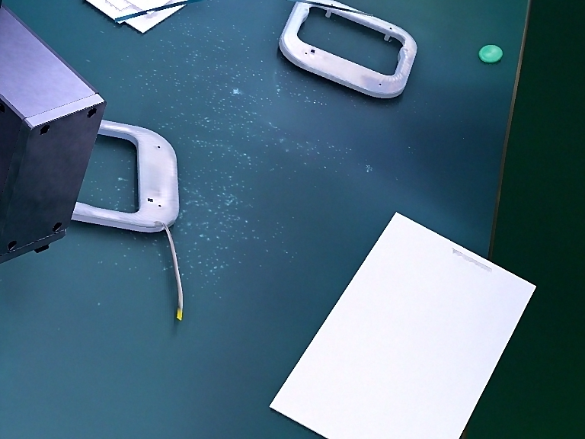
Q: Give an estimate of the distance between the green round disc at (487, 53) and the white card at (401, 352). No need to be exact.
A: ~14 inches
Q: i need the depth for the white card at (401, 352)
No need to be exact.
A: ~43 inches
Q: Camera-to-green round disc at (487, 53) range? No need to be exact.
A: ~54 inches
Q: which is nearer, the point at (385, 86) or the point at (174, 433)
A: The point at (174, 433)
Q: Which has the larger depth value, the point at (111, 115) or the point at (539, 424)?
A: The point at (539, 424)
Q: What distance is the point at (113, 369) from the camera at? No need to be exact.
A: ~40 inches
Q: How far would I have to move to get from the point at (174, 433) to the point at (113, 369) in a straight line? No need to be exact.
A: ~2 inches
